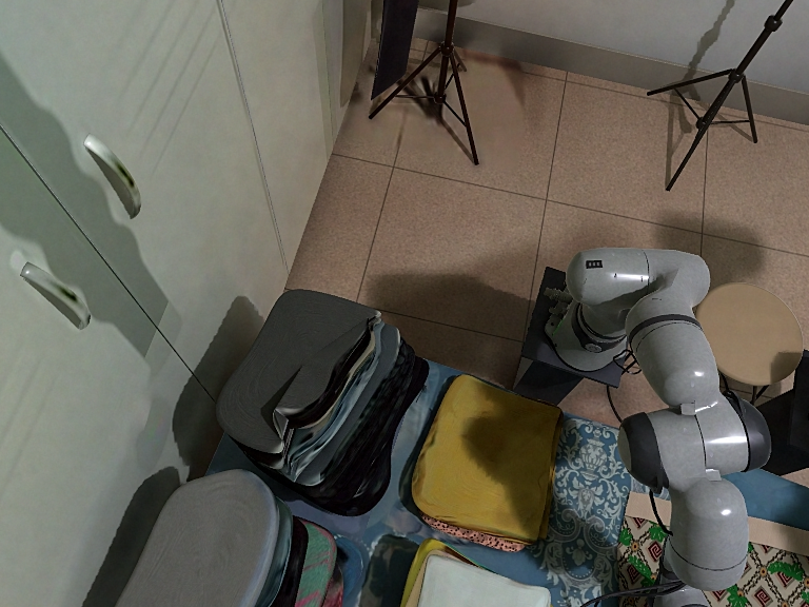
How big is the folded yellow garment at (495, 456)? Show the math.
Physical span: about 29.6 cm
Endpoints: (471, 529), (516, 395)
Span in pixels = sqrt((516 - 471)^2 + (529 - 395)^2) = 141 px
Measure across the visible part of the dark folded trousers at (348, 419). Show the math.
Physical span: about 34.1 cm
Endpoints: (311, 485), (399, 332)
Span in pixels = sqrt((399 - 311)^2 + (485 - 332)^2) = 177 px
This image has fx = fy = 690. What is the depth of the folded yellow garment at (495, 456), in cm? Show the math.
Distance = focal length * physical span / span in pixels = 690 * 29.6 / 141 = 144.9 cm
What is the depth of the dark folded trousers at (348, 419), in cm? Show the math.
Distance = focal length * physical span / span in pixels = 690 * 34.1 / 177 = 132.9 cm
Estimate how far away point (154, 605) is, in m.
1.027
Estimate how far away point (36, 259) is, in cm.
76.7
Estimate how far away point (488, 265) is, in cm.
213.2
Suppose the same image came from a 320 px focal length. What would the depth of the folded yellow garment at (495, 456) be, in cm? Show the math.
Distance = focal length * physical span / span in pixels = 320 * 29.6 / 141 = 67.2 cm
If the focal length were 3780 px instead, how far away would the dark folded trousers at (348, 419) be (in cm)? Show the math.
Distance = focal length * physical span / span in pixels = 3780 * 34.1 / 177 = 728.2 cm
